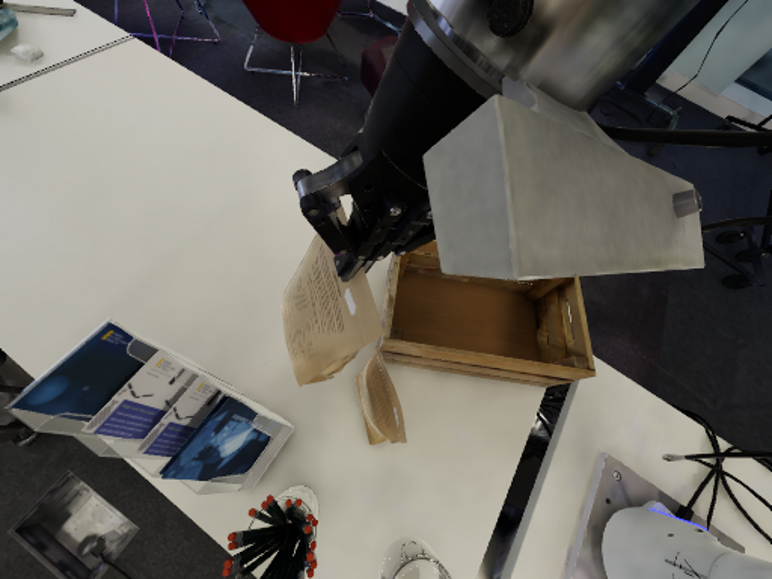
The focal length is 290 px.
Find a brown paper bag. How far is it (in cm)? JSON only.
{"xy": [327, 308], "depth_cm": 27.2}
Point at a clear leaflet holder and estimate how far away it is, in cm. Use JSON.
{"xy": [145, 462], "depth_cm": 33.5}
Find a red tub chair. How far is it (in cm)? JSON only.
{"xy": [297, 3], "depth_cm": 152.9}
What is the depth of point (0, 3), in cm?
87.0
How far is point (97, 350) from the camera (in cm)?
31.2
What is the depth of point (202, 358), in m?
0.542
